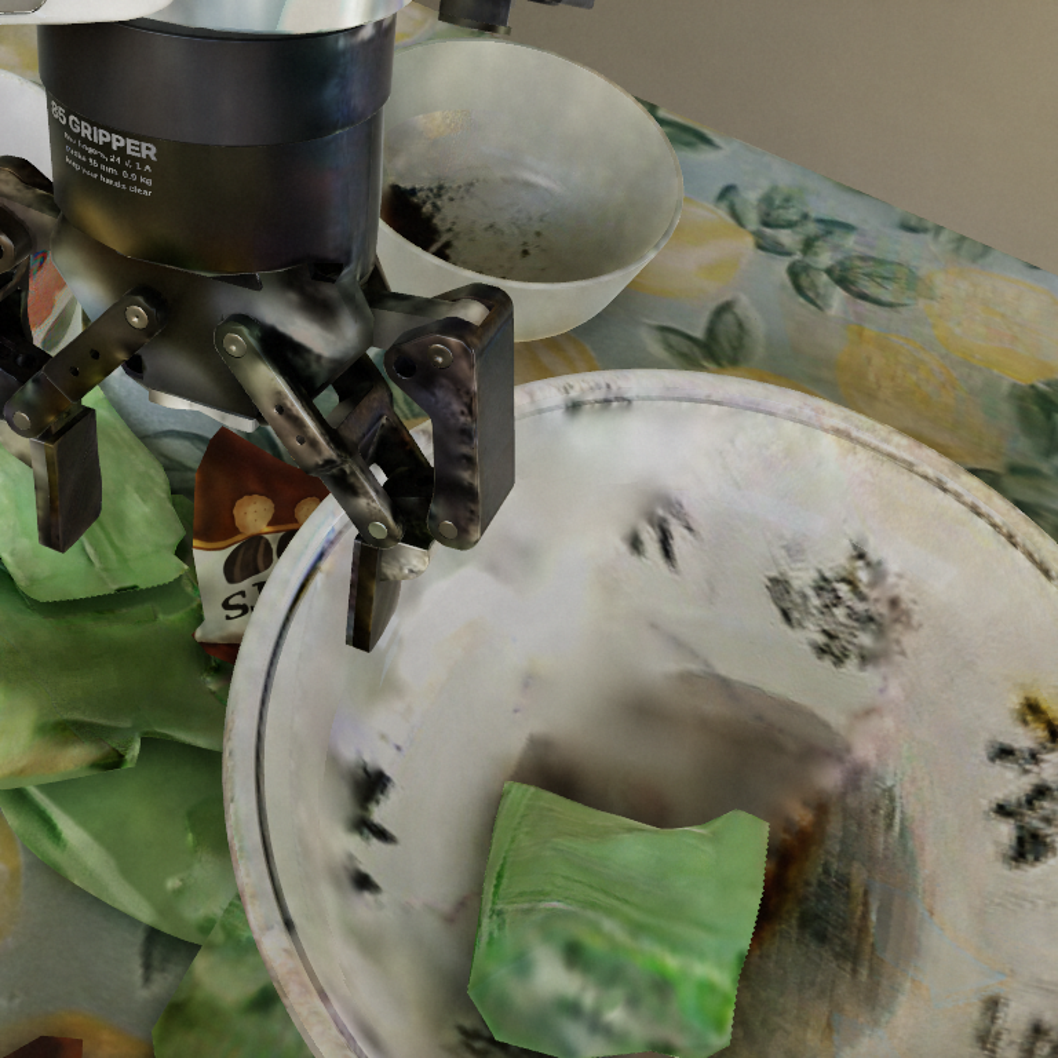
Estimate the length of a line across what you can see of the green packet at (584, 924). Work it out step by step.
Physical size ≈ 8.6 cm
Edge pixels: (479, 912), (749, 945)
Size in the image = sqrt((749 - 479)^2 + (945 - 912)^2) = 272 px
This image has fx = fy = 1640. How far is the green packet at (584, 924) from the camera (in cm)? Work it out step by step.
Depth = focal length * physical size / size in the image = 1640 * 8.6 / 272 = 51.9 cm
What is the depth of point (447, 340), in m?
0.367
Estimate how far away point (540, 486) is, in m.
0.608
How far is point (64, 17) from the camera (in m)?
0.307
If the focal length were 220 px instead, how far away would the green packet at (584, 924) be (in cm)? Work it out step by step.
Depth = focal length * physical size / size in the image = 220 * 8.6 / 272 = 7.0 cm
